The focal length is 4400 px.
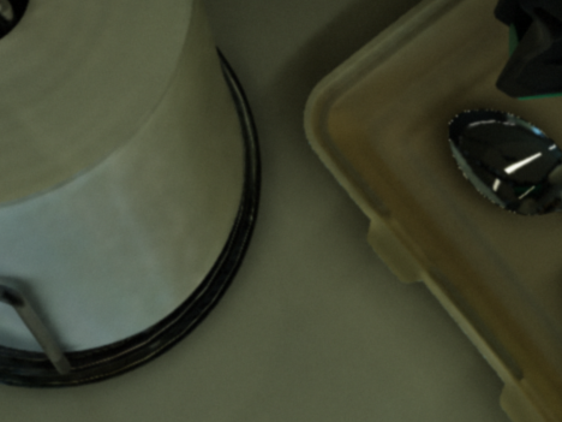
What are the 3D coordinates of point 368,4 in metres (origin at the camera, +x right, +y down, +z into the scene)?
(0.035, -0.082, 1.757)

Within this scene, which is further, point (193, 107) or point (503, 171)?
point (503, 171)

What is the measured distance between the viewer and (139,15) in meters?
1.43

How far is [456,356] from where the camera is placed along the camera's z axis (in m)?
1.73

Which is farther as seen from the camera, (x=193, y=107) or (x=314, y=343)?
(x=314, y=343)

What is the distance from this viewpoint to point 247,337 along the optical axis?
5.690ft

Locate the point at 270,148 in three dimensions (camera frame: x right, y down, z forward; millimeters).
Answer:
(-4, -25, 1748)

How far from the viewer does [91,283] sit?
1.58 m

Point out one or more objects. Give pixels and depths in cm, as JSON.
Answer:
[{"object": "spoon", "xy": [494, 138], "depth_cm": 172.8}]

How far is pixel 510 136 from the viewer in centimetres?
172.9

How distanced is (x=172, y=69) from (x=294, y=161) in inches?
12.67

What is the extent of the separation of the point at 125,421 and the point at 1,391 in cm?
5.0

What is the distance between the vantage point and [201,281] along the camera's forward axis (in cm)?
169.7

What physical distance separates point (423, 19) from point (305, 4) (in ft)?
0.18

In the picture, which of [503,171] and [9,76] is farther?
[503,171]

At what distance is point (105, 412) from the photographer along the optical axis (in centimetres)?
173.1

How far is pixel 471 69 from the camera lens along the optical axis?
1.75 meters

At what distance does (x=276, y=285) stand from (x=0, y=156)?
32.9cm
